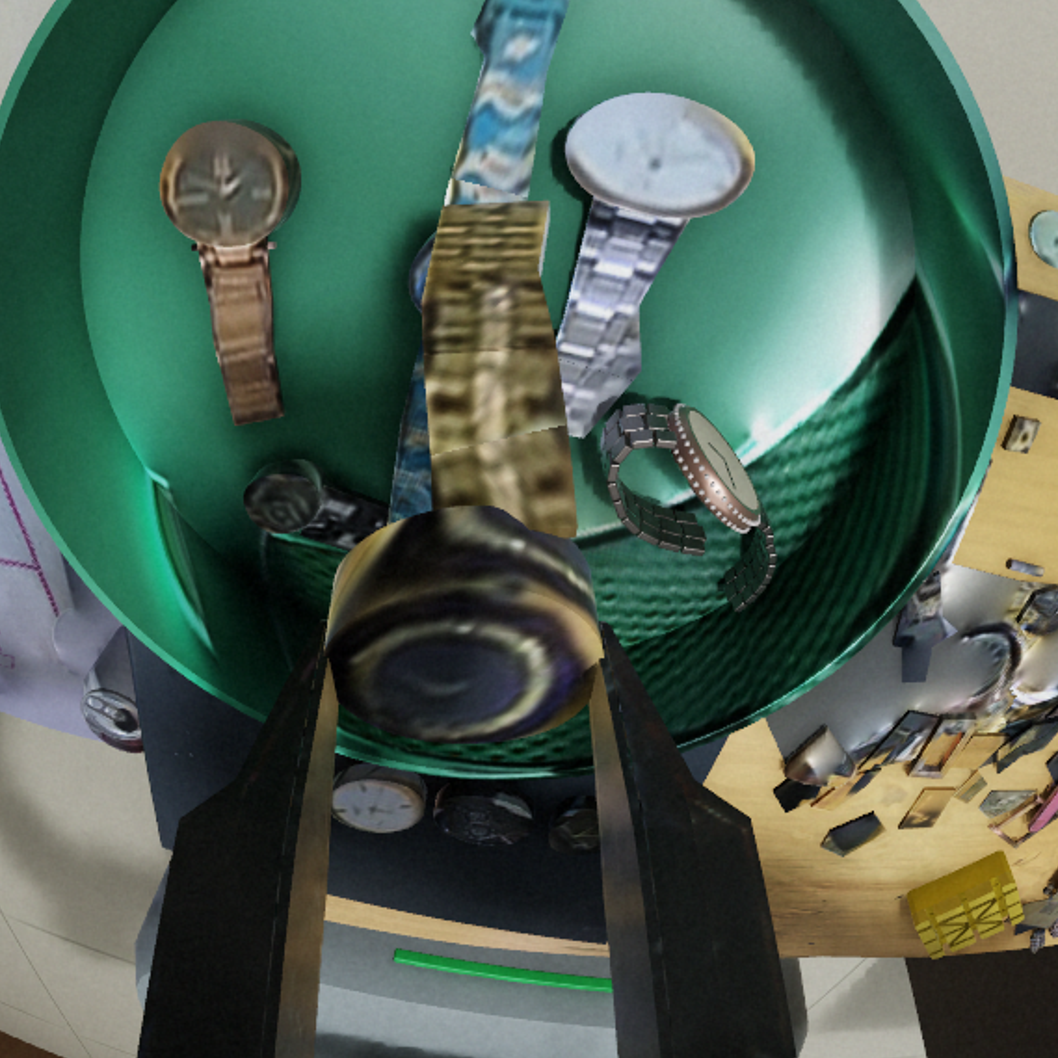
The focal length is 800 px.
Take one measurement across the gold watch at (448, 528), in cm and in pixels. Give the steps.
True size ≈ 6.1 cm
Endpoints: (422, 310), (474, 743)
Size in pixels = √((474 - 422)² + (743 - 310)²) = 436 px
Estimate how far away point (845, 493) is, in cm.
22.9
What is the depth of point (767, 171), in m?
0.189
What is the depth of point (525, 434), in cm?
10.0
